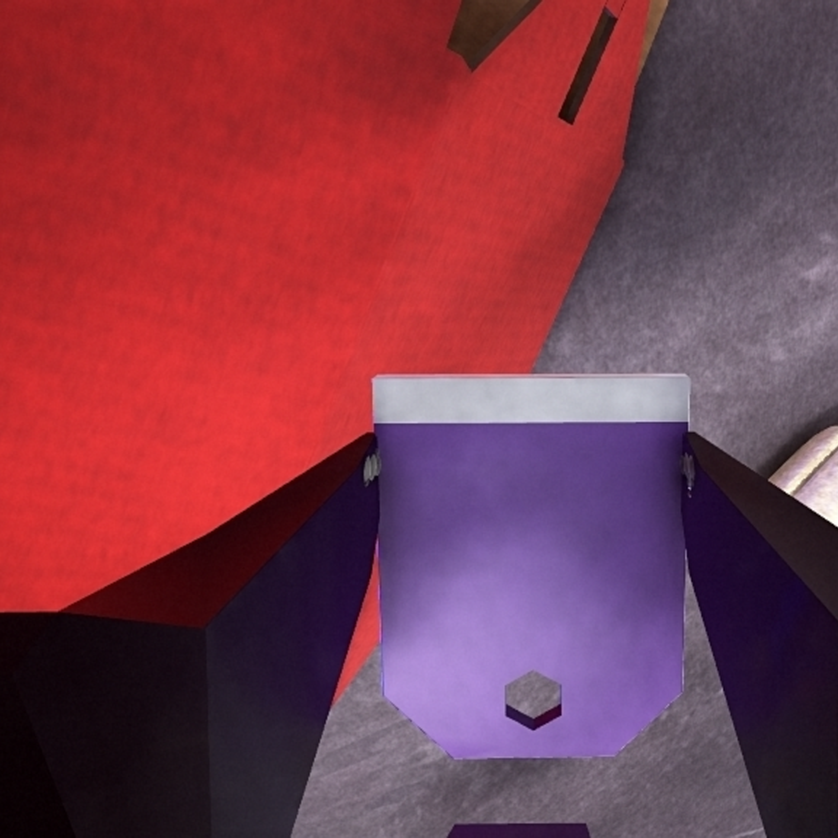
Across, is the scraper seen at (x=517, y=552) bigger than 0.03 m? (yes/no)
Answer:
Yes.
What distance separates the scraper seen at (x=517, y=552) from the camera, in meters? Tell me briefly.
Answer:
Roughly 0.138 m from the viewpoint.
